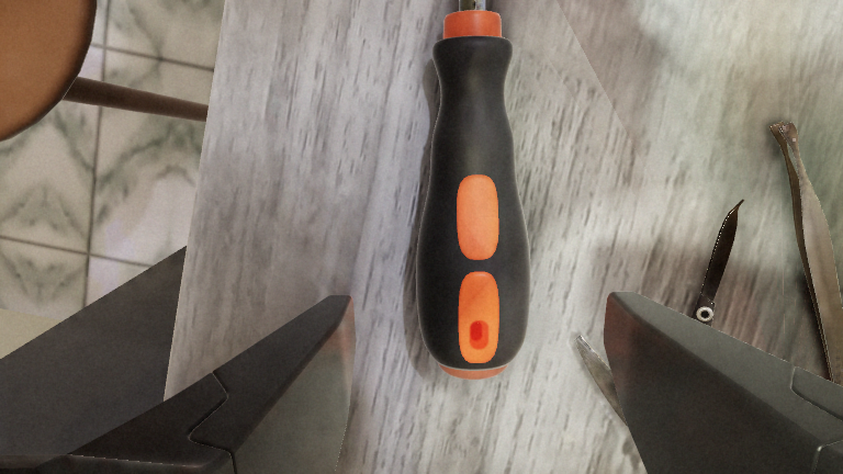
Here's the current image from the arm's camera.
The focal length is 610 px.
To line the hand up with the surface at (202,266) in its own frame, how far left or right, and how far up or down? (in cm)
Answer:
The in-plane displacement from the gripper axis to the surface at (202,266) amounts to 7.7 centimeters to the left and 2.2 centimeters down.
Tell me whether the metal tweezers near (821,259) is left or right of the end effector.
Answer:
It's right for the metal tweezers near (821,259).
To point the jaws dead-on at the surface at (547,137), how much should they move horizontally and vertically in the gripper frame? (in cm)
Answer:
To line the gripper up with the surface at (547,137) in its own frame, it should move 2.4 centimeters to the right and 1.6 centimeters up.
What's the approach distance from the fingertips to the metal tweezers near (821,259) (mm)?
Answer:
64 millimeters.
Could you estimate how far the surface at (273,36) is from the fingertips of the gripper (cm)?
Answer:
Around 10.5 centimeters to the surface at (273,36).
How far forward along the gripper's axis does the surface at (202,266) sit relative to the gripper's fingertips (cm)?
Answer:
7.1 centimeters or so.
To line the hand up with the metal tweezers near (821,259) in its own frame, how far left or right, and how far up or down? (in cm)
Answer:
Aligning the claw with the metal tweezers near (821,259) in gripper coordinates takes 10.2 centimeters to the right and 1.6 centimeters down.
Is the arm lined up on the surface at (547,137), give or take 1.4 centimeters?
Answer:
No
